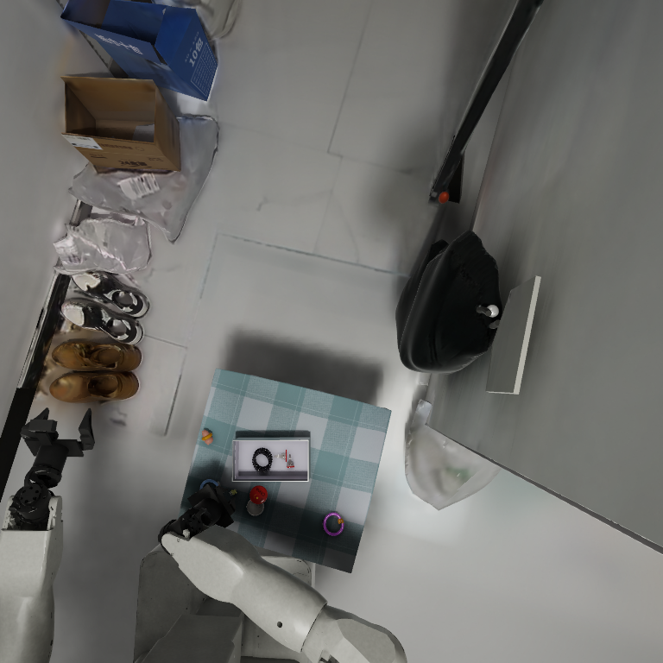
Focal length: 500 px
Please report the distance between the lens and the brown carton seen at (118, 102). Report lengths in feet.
5.2 feet.
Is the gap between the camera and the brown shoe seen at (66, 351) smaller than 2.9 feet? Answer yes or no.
No.
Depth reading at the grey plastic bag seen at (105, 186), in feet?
5.5 feet.
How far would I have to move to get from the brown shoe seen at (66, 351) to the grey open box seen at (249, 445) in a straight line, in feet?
2.8 feet.
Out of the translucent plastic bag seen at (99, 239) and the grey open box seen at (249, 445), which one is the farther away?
The translucent plastic bag.
